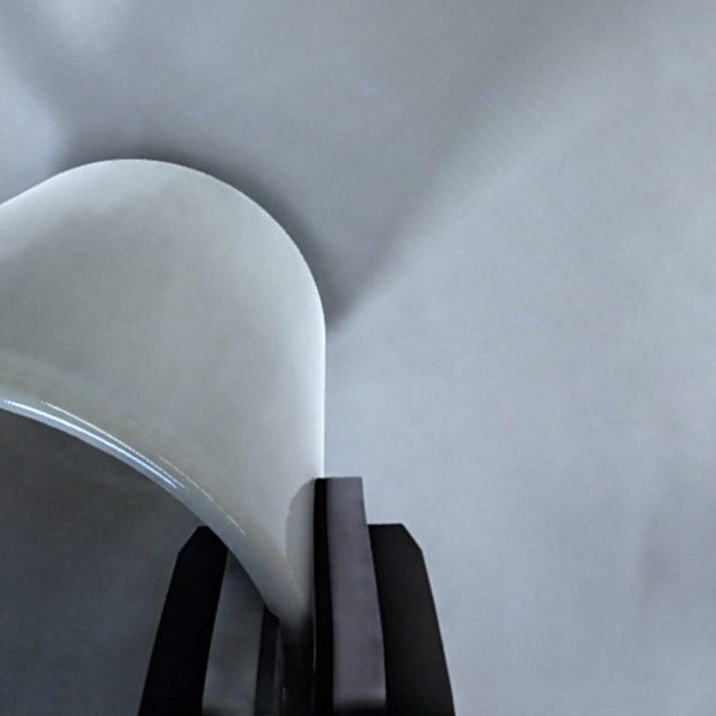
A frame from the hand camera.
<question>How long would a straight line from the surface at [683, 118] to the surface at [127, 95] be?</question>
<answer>13 centimeters.</answer>
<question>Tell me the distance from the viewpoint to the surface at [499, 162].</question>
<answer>17 centimeters.</answer>
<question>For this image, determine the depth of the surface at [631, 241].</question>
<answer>18 centimeters.</answer>
